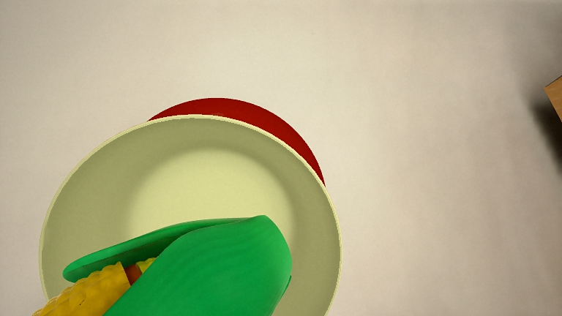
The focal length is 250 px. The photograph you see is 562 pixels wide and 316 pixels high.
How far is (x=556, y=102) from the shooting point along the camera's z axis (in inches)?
6.72

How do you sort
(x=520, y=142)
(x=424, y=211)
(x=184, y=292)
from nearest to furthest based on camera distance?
(x=184, y=292), (x=424, y=211), (x=520, y=142)

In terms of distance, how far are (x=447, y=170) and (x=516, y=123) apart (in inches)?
3.13

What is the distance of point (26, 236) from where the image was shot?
9.9 cm

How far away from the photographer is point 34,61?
11.8 centimetres

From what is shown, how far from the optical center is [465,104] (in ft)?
0.58

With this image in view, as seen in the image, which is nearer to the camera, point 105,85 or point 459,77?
point 105,85

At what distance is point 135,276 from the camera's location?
6.0 centimetres

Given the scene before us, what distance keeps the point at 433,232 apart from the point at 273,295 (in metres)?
0.11

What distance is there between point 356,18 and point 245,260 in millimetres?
175

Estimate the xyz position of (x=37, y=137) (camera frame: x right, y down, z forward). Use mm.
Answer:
(-105, -9, 110)

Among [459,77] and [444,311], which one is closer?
[444,311]

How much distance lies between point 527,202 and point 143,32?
25.4cm

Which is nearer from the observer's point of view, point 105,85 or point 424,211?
point 105,85

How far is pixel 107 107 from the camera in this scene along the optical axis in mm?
120

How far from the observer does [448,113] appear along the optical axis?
170 millimetres

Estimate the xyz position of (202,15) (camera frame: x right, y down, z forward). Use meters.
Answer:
(-0.045, -0.082, 0.146)

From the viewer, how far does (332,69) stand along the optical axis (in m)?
0.16

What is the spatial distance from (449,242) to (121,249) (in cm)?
15.9

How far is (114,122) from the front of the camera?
0.390ft

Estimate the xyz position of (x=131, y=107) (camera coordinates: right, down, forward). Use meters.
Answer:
(-0.072, -0.024, 0.122)

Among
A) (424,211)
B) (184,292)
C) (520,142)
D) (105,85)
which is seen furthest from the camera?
(520,142)

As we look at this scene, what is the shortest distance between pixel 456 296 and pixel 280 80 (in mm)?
151
